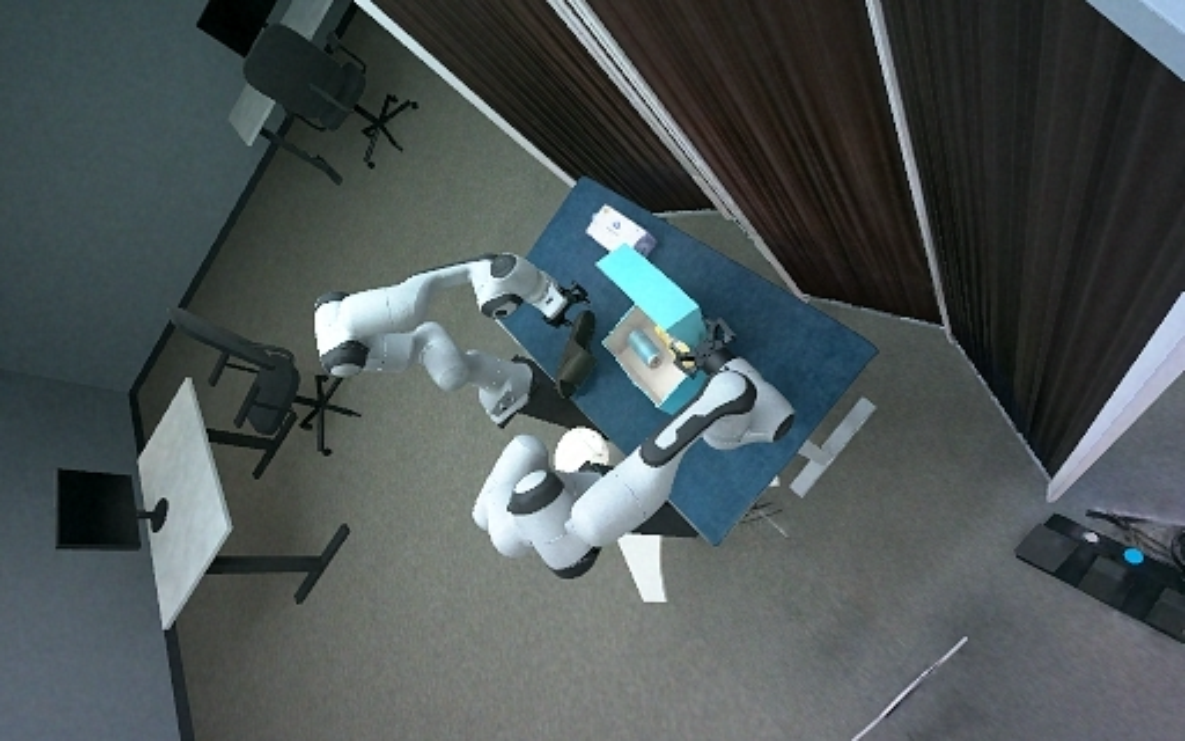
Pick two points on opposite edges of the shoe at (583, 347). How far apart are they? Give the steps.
Physical size ≈ 27.6 cm
Endpoints: (565, 397), (594, 317)
Size in the image = √((594 − 565)² + (397 − 317)²) = 85 px
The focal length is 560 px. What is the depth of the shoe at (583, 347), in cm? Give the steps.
Distance from the camera = focal length × physical size ÷ size in the image = 560 × 27.6 ÷ 85 = 181.8 cm
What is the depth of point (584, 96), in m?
1.89
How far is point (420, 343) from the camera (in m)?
1.60
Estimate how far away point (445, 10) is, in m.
1.65
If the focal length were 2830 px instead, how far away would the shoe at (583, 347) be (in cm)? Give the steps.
Distance from the camera = focal length × physical size ÷ size in the image = 2830 × 27.6 ÷ 85 = 918.9 cm
